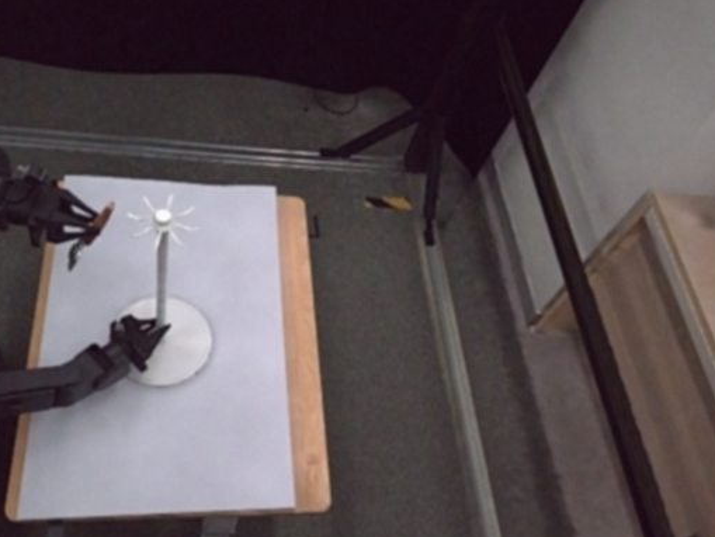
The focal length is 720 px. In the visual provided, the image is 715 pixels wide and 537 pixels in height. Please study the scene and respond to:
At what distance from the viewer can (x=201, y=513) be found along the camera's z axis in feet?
4.40

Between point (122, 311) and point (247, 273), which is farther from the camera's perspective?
point (247, 273)

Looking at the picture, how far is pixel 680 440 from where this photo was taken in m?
1.87

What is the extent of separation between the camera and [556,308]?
7.838ft

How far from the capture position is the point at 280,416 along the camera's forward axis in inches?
57.86

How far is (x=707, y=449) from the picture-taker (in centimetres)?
178.2

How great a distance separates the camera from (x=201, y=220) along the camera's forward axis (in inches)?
67.09

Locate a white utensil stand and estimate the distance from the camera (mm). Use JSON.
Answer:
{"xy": [191, 339], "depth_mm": 1508}

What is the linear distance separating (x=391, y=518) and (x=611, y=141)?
1.25 m

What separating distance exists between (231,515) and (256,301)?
1.549 feet

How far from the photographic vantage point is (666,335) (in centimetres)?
194.6

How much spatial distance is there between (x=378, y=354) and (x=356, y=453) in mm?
346

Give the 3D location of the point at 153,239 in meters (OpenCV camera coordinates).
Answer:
(-0.468, -0.066, 1.640)

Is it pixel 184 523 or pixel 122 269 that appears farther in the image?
pixel 184 523

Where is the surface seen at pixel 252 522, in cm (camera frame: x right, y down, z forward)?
(-28.5, 68.5, 192.1)

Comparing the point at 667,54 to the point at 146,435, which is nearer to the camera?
the point at 146,435

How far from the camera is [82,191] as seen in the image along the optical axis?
1.67m

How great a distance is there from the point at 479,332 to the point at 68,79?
69.65 inches
